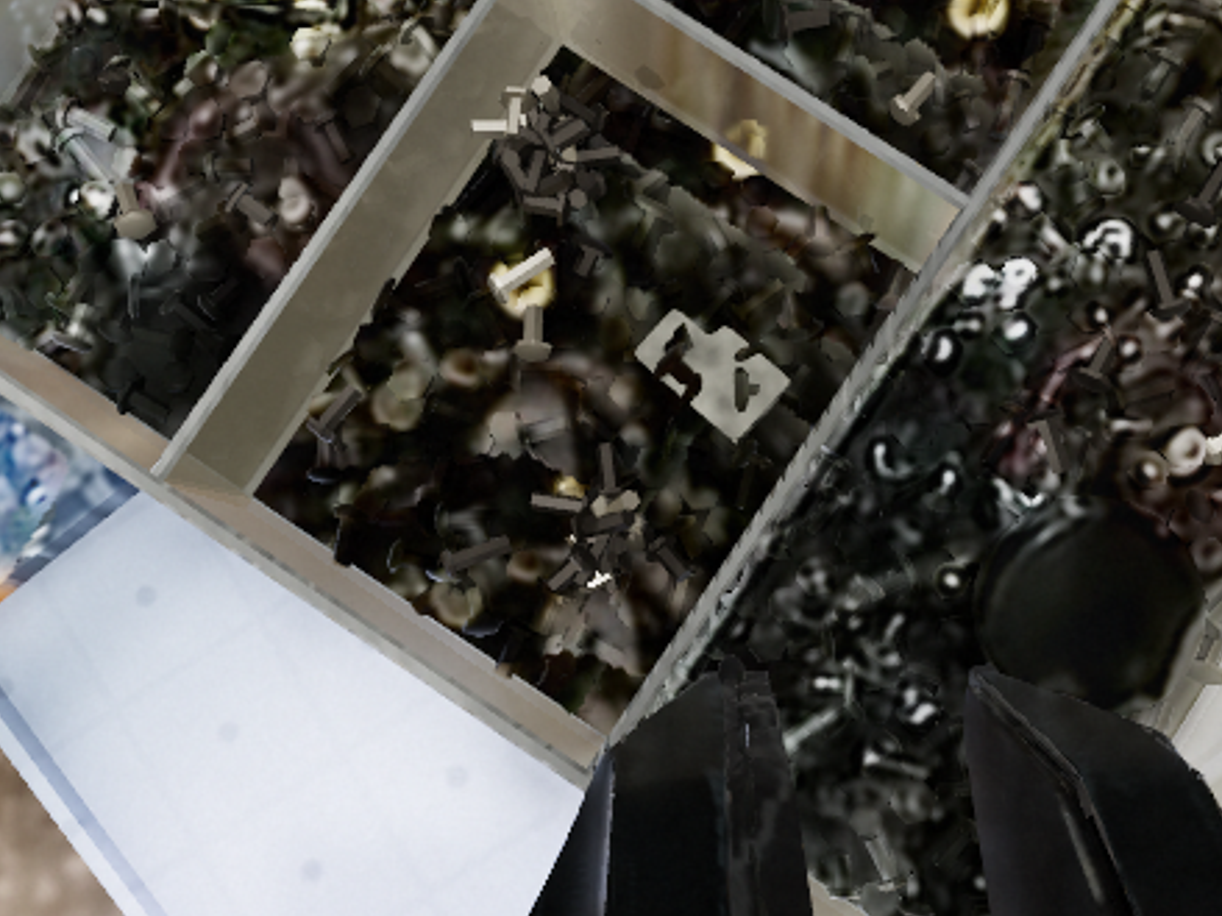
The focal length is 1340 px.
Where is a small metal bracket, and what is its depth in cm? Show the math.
Location: (713, 363)
Endpoints: (659, 323), (765, 413)
Apparent size = sqrt((765 - 659)**2 + (413 - 323)**2) = 139 px
Physical size ~ 1.4 cm
Distance from the camera = focal length * physical size / apparent size = 1340 * 1.4 / 139 = 13.5 cm
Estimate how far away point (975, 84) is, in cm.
13.5
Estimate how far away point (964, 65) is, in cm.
13.7
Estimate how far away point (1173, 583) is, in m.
0.13
